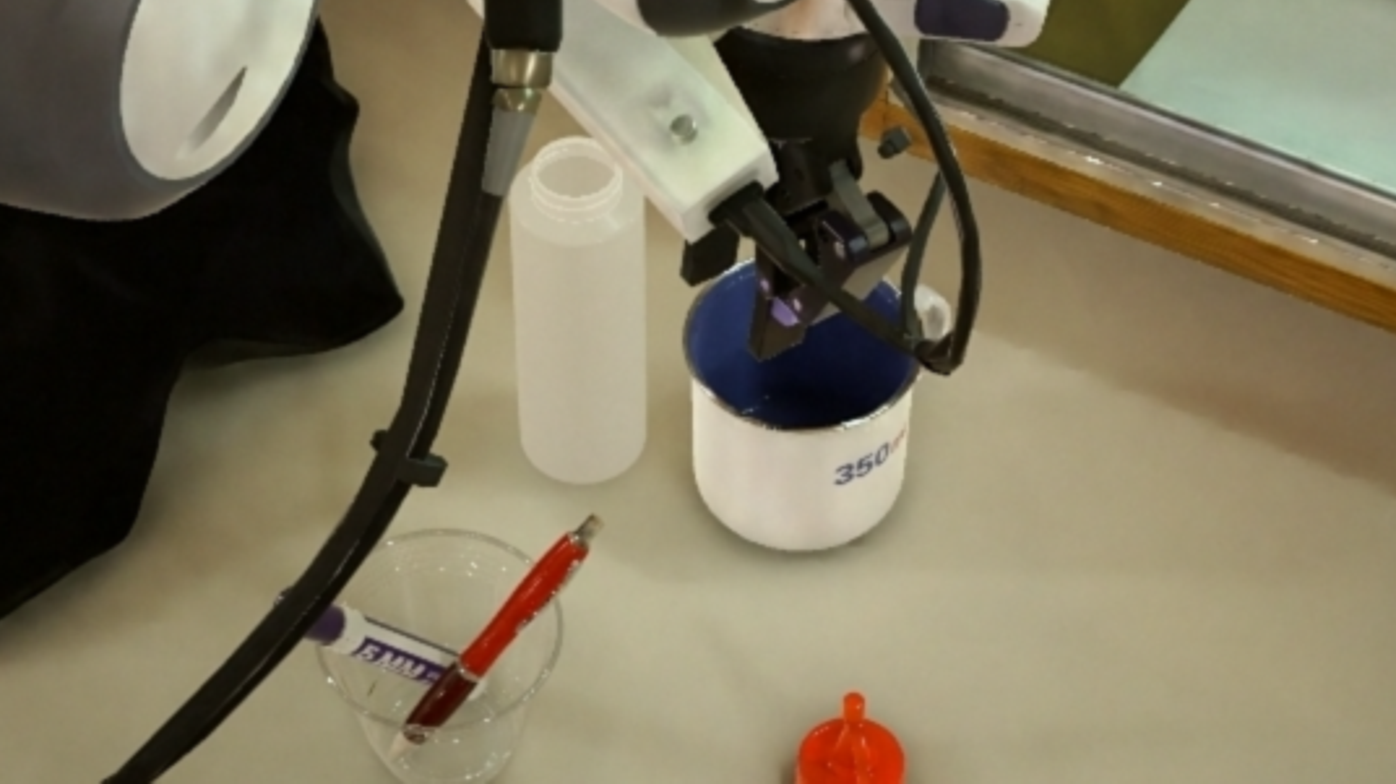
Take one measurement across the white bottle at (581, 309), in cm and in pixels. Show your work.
Actual span ≈ 5.2 cm
Opposite edges: (516, 313), (645, 306)
Apparent span = √((645 − 516)² + (313 − 306)²) = 129 px
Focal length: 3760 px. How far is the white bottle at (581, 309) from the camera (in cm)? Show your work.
Depth = focal length × actual span / apparent span = 3760 × 5.2 / 129 = 151.6 cm
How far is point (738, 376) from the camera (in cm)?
157.9
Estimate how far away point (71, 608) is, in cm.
153.0
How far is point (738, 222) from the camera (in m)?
1.21
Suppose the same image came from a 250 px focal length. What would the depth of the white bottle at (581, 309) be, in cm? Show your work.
Depth = focal length × actual span / apparent span = 250 × 5.2 / 129 = 10.1 cm
